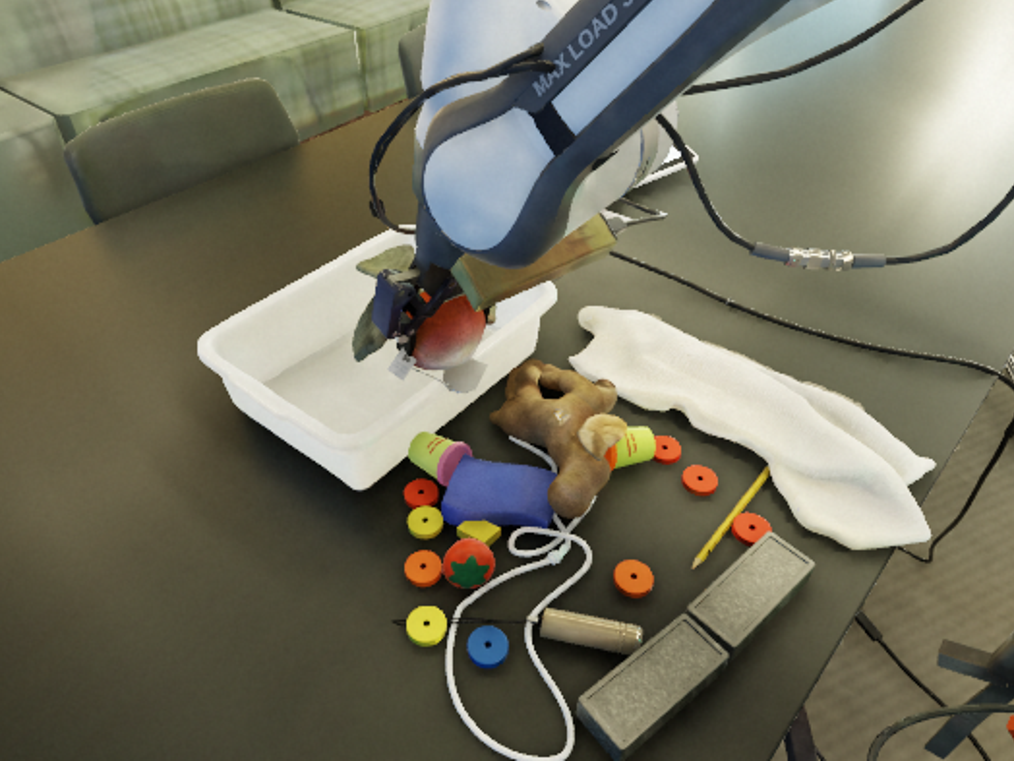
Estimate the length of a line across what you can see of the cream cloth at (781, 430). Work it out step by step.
Physical size ~ 44.0 cm
Edges: (598, 306), (930, 532)
Size in the image = sqrt((930 - 598)**2 + (532 - 306)**2) = 402 px
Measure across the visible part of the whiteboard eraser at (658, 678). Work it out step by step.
Physical size ~ 12.8 cm
Edges: (593, 735), (710, 635)
Size in the image = sqrt((710 - 593)**2 + (735 - 635)**2) = 154 px
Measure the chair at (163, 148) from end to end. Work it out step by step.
Physical size ~ 40.2 cm
Edges: (75, 183), (280, 102)
Size in the image = sqrt((280 - 75)**2 + (183 - 102)**2) = 220 px
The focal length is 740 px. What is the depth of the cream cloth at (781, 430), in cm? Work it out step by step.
Depth = focal length * physical size / size in the image = 740 * 44.0 / 402 = 81.0 cm
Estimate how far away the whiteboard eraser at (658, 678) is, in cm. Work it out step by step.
Depth = focal length * physical size / size in the image = 740 * 12.8 / 154 = 61.5 cm
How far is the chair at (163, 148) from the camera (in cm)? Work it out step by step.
Depth = focal length * physical size / size in the image = 740 * 40.2 / 220 = 135.2 cm
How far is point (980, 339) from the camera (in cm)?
93.6
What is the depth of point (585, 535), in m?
0.731
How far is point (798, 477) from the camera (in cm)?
75.0
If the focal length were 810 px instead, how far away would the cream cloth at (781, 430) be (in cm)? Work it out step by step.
Depth = focal length * physical size / size in the image = 810 * 44.0 / 402 = 88.7 cm
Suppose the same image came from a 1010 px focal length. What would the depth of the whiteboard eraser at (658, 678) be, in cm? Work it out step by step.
Depth = focal length * physical size / size in the image = 1010 * 12.8 / 154 = 83.9 cm
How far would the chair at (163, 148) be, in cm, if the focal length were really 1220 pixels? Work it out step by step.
Depth = focal length * physical size / size in the image = 1220 * 40.2 / 220 = 222.9 cm
